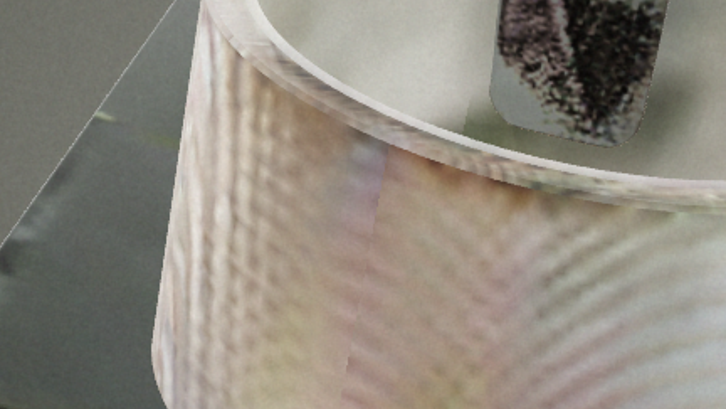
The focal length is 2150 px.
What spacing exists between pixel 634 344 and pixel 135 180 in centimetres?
45.2

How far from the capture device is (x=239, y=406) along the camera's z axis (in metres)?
0.24

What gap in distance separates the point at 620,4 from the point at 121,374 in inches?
12.14

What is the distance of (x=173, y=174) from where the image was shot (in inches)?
26.39

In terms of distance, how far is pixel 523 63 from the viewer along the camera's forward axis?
0.29 metres

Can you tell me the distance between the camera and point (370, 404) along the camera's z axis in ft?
0.75

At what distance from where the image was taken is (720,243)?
8.56 inches

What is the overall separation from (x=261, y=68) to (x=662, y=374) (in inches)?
2.10

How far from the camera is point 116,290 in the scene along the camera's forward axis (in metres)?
0.60

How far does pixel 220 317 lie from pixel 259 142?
0.075 feet

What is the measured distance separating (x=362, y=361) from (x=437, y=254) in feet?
0.05

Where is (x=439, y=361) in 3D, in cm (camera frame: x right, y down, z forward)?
(0.8, 1.6, 22.4)

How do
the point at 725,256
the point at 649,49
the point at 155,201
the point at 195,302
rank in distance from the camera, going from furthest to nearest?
the point at 155,201 > the point at 649,49 > the point at 195,302 > the point at 725,256

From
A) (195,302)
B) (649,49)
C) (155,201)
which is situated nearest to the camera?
(195,302)

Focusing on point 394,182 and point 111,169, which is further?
point 111,169

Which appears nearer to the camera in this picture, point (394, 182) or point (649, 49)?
point (394, 182)

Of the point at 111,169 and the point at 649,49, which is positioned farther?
the point at 111,169

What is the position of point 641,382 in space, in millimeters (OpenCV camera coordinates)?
(29, 19, 224)

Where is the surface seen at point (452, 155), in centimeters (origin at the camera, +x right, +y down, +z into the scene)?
(0.9, -0.5, 21.6)

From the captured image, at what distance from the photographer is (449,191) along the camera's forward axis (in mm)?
216

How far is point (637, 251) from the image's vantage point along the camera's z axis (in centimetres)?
21.6

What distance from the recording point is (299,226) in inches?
8.97
